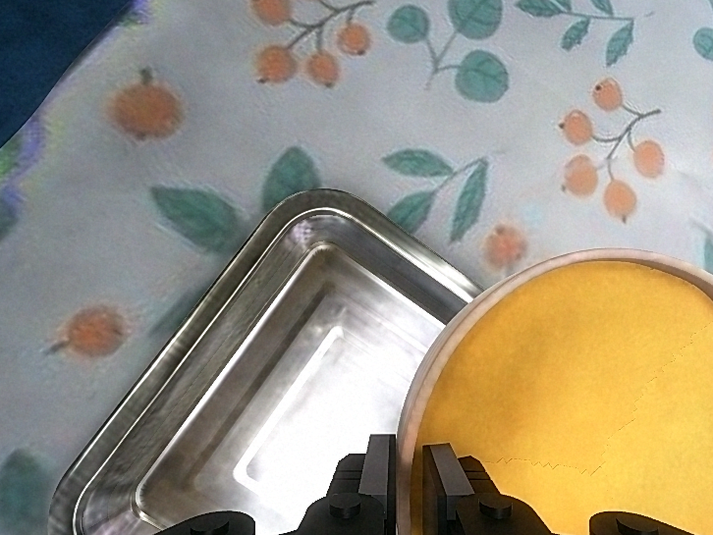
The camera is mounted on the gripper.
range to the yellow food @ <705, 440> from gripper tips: 8.6 centimetres
